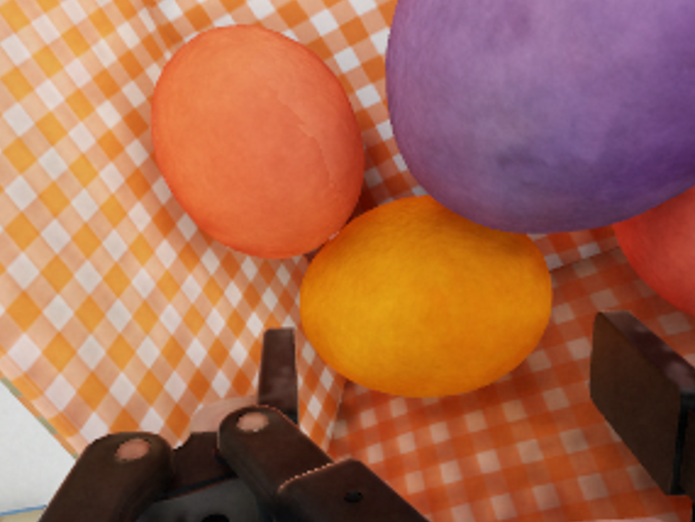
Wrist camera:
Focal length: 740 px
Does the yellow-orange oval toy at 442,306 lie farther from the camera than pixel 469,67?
Yep.

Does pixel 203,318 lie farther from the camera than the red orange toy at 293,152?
Yep.

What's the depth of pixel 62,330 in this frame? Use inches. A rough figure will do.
Looks like 6 in.

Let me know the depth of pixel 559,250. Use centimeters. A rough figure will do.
Close to 21 cm.

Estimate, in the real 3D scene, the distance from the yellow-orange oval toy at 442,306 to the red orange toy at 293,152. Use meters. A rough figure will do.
Just about 0.05 m.

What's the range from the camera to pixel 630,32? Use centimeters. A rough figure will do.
11 cm from the camera.

